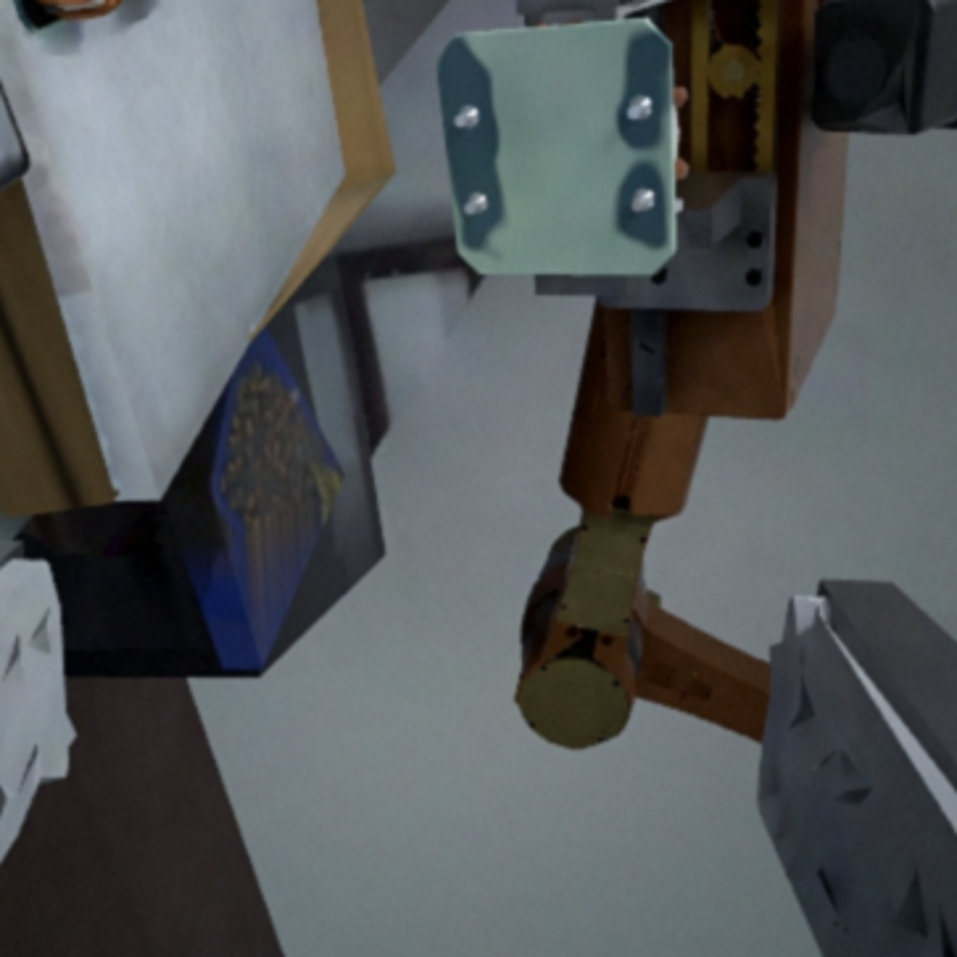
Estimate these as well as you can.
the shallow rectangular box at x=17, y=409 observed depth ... 32.1cm
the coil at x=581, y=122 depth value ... 17.1cm
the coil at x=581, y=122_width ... 3.6cm
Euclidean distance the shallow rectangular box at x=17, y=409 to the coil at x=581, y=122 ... 20.6cm
